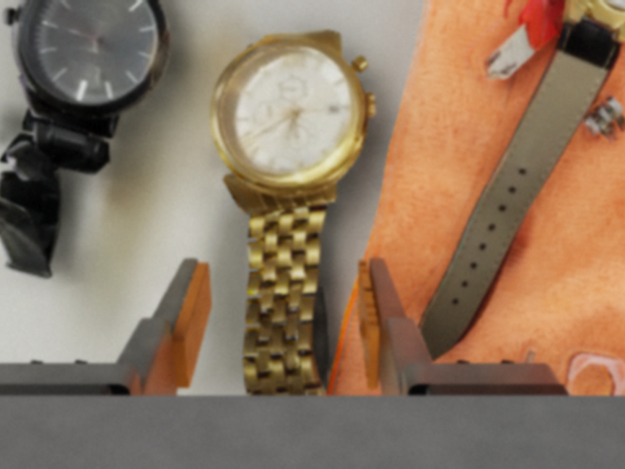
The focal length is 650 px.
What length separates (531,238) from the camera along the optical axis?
21.0 cm

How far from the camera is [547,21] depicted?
200mm

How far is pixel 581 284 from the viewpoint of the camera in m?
0.212

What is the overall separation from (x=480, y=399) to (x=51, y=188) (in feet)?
0.513

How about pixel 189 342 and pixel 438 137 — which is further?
pixel 438 137

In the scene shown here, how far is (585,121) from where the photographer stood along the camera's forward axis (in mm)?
206

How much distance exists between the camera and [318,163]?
0.187 metres

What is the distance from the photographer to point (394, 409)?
0.097 m

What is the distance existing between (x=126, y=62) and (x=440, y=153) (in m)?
0.100

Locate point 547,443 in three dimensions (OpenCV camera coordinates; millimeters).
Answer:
(33, 29, 91)

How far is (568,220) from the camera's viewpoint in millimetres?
211

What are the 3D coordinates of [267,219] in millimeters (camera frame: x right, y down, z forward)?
(-14, -5, 199)

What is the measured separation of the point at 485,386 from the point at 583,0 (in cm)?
13.0

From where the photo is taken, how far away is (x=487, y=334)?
214 millimetres

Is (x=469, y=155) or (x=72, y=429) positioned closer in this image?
(x=72, y=429)

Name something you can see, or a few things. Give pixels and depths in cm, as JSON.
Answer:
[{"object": "white plastic ring", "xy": [622, 372], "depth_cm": 21.2}, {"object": "leather strap watch", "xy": [534, 155], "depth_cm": 20.3}, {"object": "black watch", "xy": [83, 80], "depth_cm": 18.9}, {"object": "big gold watch", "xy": [319, 113], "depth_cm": 18.8}, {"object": "bracelet links", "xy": [601, 111], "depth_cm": 20.5}]

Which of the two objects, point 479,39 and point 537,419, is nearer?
point 537,419

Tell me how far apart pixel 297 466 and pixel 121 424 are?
0.088ft
